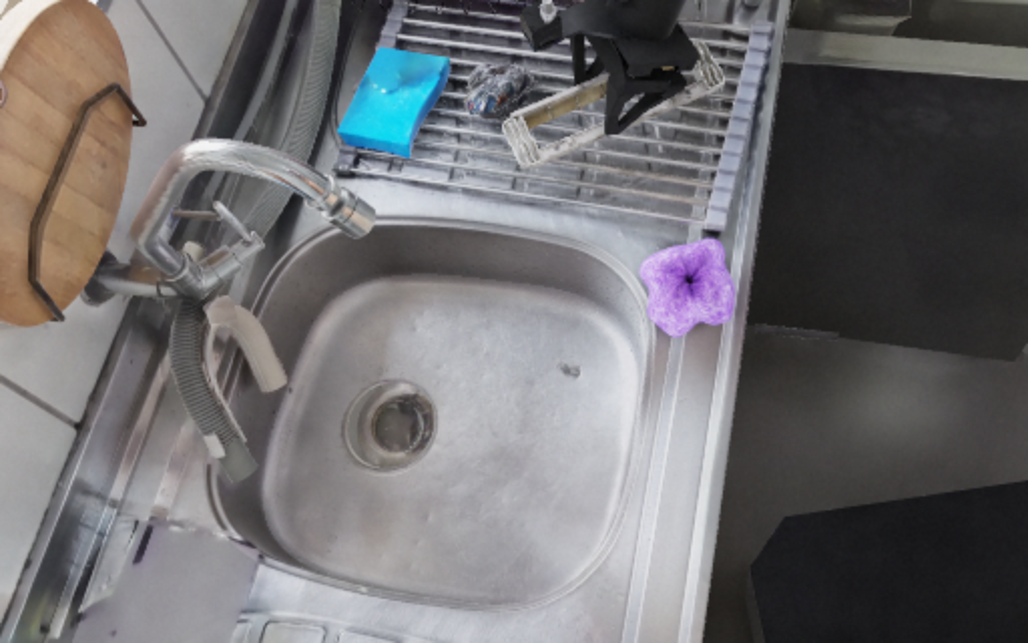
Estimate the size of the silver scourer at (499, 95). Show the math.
Real span ≈ 5.4 cm
Edges: (499, 62), (499, 120)
Span in the image = 120 - 62 = 58 px
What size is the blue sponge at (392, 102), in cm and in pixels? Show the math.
Real span ≈ 10.8 cm
Edges: (370, 148), (418, 52)
Span in the image = sqrt((418 - 370)^2 + (148 - 52)^2) = 107 px
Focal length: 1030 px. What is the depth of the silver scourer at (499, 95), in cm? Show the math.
Distance from the camera = focal length * real span / span in the image = 1030 * 5.4 / 58 = 95.9 cm
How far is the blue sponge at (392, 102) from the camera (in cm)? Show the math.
Distance from the camera = focal length * real span / span in the image = 1030 * 10.8 / 107 = 104.0 cm
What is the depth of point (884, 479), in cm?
167.2
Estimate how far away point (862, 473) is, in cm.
168.2
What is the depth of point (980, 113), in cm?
108.9
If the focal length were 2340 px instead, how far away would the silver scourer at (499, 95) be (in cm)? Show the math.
Distance from the camera = focal length * real span / span in the image = 2340 * 5.4 / 58 = 217.9 cm
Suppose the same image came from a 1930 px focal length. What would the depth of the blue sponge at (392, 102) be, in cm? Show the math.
Distance from the camera = focal length * real span / span in the image = 1930 * 10.8 / 107 = 194.8 cm
